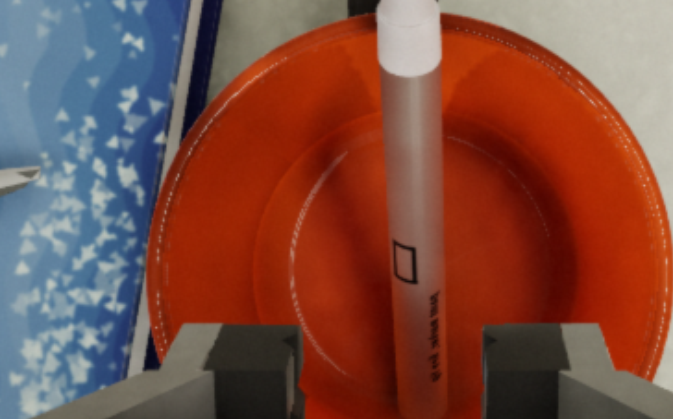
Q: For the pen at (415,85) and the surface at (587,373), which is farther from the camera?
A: the pen at (415,85)
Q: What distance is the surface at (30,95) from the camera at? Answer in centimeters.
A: 28.4 centimeters
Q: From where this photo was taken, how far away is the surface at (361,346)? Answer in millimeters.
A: 292 millimeters
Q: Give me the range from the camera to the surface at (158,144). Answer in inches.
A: 11.1 inches
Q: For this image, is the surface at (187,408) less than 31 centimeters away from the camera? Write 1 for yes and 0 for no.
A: 1
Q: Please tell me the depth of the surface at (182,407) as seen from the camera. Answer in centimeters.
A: 14.3 centimeters
